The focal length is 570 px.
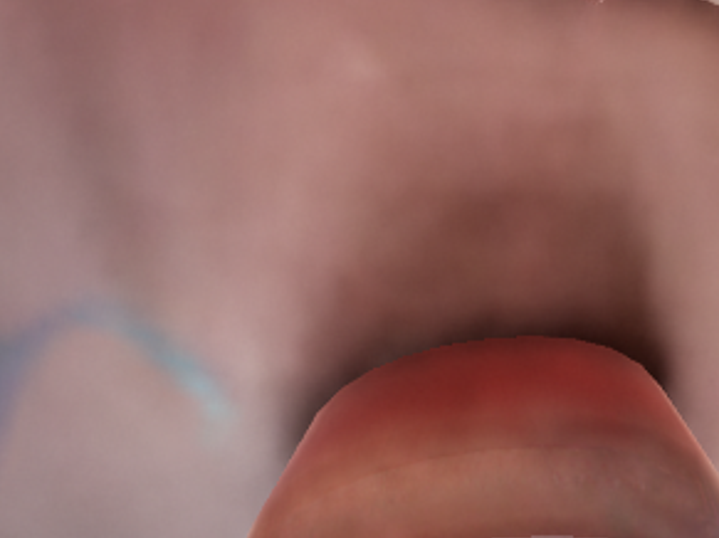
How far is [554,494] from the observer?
0.057 metres

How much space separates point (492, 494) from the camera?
5.9 centimetres

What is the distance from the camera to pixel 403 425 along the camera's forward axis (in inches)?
2.67

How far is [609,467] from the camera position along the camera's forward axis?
0.057 meters

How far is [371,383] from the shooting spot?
8.4cm

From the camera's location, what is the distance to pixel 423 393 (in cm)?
7.4

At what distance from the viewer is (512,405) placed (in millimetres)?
65

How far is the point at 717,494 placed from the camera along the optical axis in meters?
0.058
